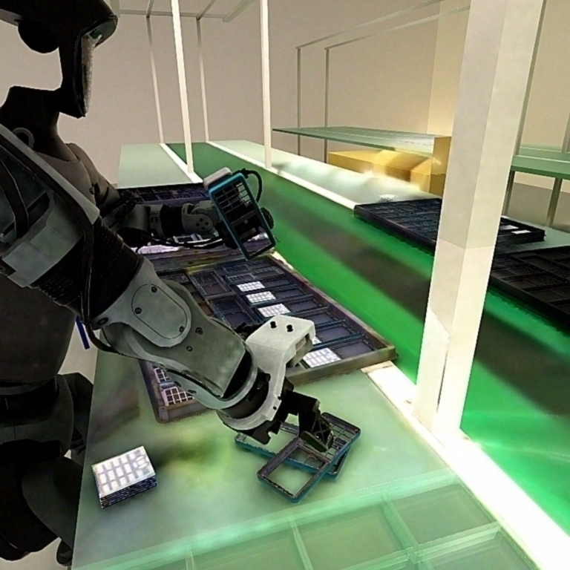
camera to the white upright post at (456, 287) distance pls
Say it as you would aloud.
four hundred sixty-three millimetres
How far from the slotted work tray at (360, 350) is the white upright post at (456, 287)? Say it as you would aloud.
two hundred eighty-one millimetres
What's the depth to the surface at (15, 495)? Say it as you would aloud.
five hundred thirty-four millimetres
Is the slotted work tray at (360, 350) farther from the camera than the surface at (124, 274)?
yes
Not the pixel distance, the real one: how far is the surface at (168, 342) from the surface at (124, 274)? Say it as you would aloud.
fifty-four millimetres
